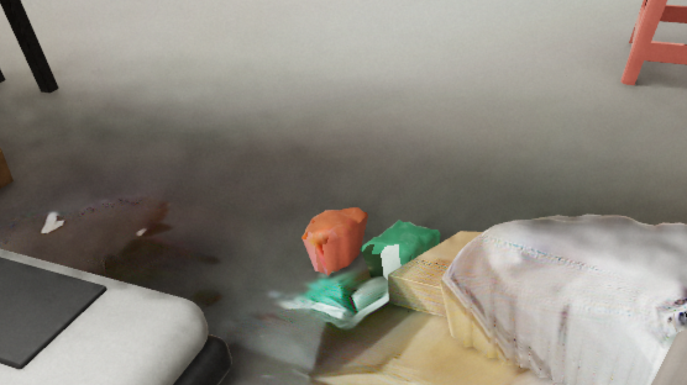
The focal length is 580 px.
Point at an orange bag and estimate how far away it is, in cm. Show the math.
Pixel: (329, 248)
Opposite edges: (307, 252), (366, 223)
Apparent span = sqrt((366 - 307)^2 + (252 - 223)^2) = 66 px
Physical span ≈ 12.4 cm
Distance = focal length * physical span / apparent span = 580 * 12.4 / 66 = 109.0 cm
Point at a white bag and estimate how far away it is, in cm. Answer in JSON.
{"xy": [630, 326], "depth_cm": 72.0}
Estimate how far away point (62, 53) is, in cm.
199.6
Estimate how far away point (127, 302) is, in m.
0.77
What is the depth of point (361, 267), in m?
1.09
